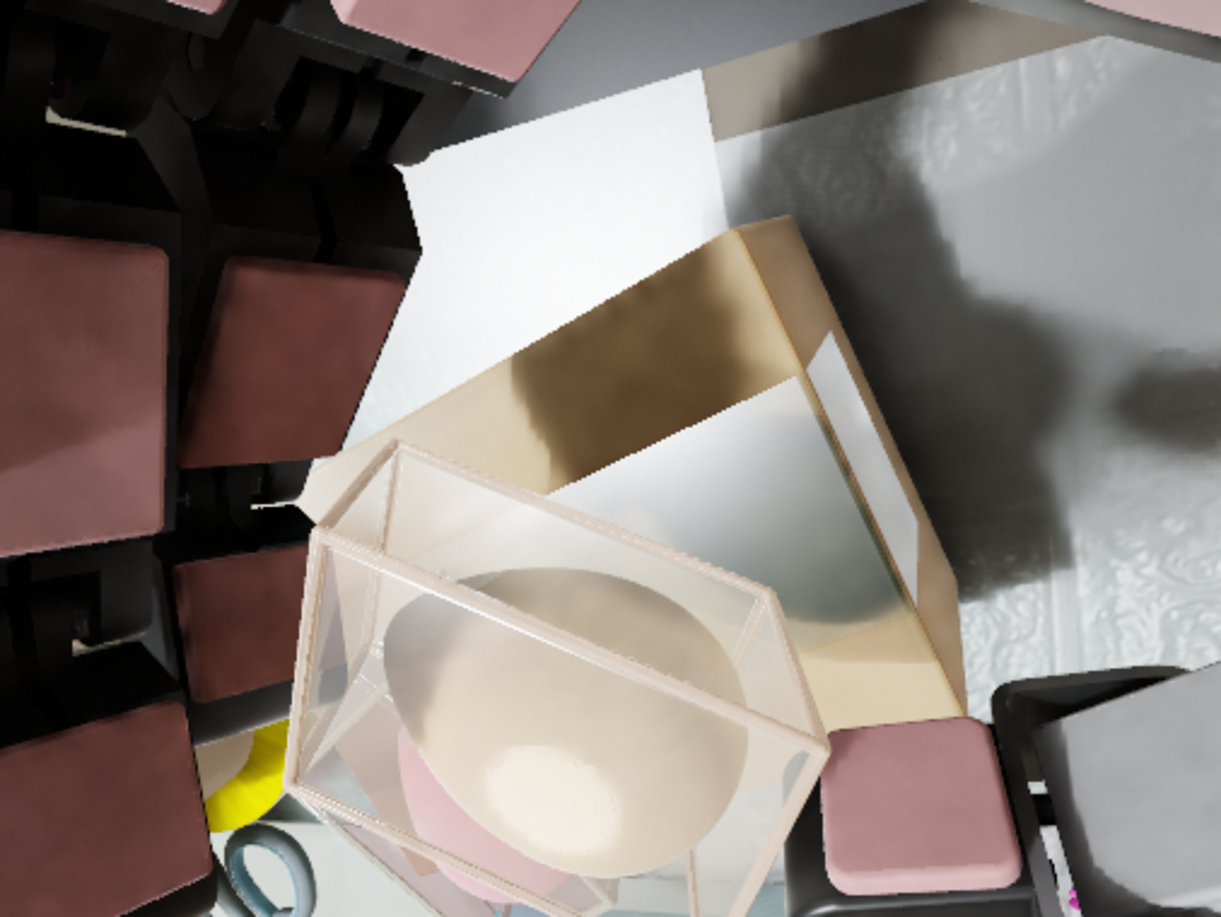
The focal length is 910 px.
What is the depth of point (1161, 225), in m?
0.218
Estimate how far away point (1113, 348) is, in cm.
23.1
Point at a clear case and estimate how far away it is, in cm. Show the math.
Position in the image: (430, 703)
Endpoints: (304, 584), (798, 817)
Span in pixels = sqrt((798 - 304)^2 + (817 - 584)^2) = 546 px
Real span: about 6.9 cm
Distance = focal length * real span / span in pixels = 910 * 6.9 / 546 = 11.5 cm
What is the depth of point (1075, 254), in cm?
22.6
